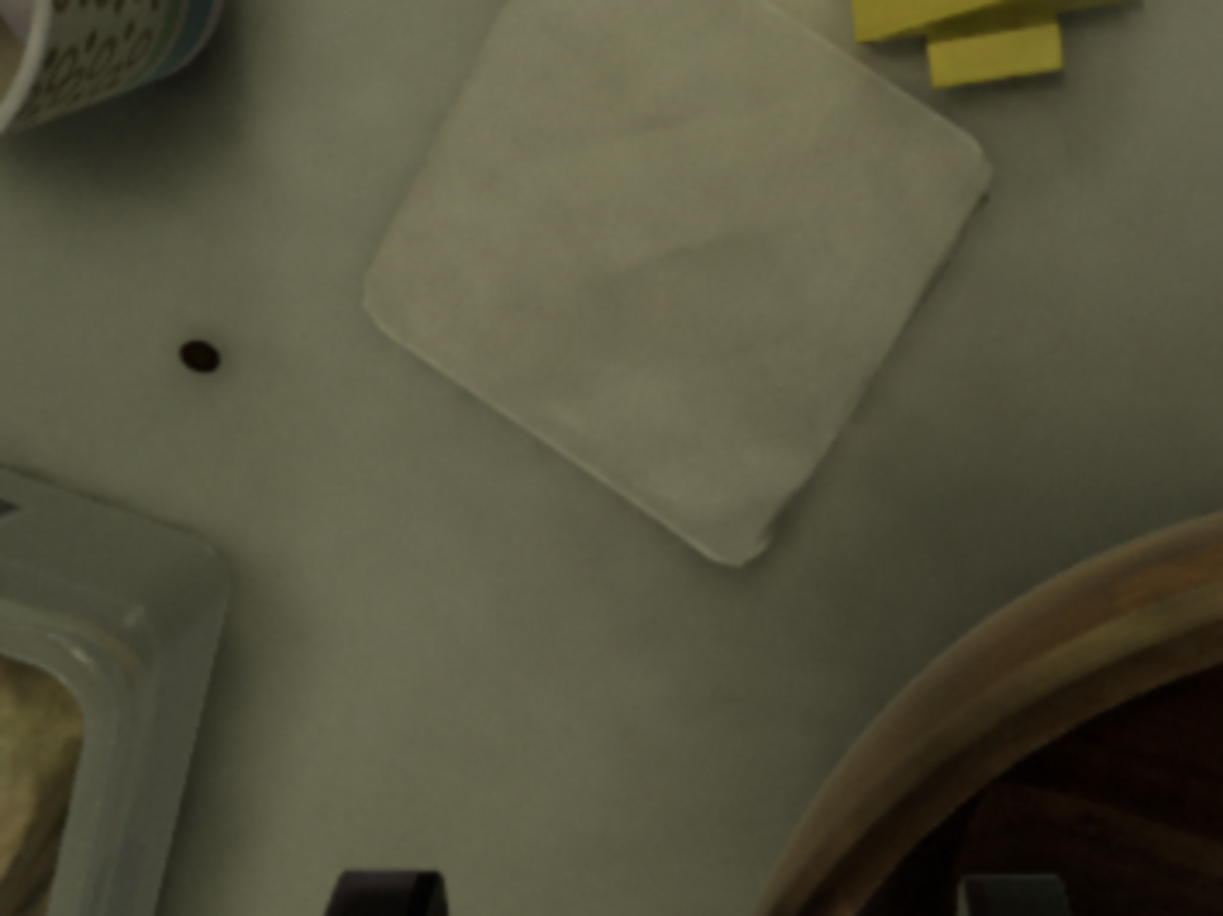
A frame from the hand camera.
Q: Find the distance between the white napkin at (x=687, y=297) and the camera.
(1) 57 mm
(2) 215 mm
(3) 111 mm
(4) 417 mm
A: (4) 417 mm
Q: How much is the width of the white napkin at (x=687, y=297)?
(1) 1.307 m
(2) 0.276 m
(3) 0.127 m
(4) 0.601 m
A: (3) 0.127 m
